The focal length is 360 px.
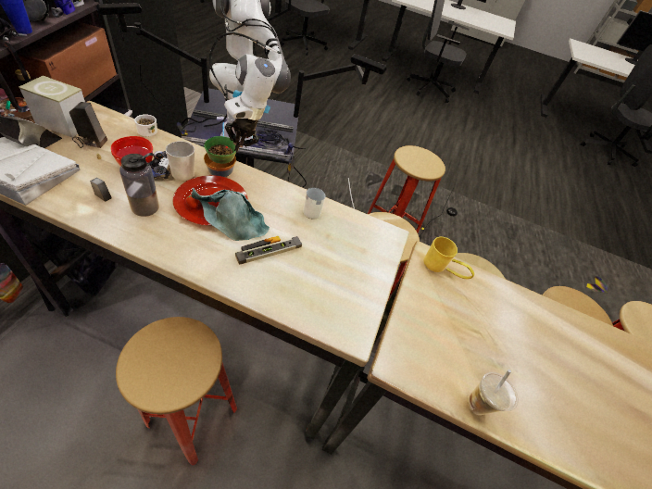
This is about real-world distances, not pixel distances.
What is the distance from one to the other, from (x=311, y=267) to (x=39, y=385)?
1.519 meters

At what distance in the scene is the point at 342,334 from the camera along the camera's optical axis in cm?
108.2

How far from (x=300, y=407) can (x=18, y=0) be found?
2197 mm

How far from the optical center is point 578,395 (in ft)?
3.605

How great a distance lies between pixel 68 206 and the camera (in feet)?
3.922

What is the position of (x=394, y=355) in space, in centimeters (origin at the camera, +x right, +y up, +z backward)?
(20.3, -32.6, -107.2)

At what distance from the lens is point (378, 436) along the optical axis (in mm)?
1832

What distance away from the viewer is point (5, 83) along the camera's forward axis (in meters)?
1.507

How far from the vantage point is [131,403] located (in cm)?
115.4

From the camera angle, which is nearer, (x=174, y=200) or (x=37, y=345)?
(x=174, y=200)

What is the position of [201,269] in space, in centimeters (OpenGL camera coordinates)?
(-39.1, -7.7, -113.8)

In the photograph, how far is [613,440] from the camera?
40.52 inches

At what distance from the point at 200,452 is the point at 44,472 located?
0.615 meters

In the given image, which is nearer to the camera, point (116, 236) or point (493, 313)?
point (116, 236)

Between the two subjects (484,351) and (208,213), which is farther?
(208,213)

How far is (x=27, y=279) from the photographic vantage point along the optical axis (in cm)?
205.3

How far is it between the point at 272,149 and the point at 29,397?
1644mm
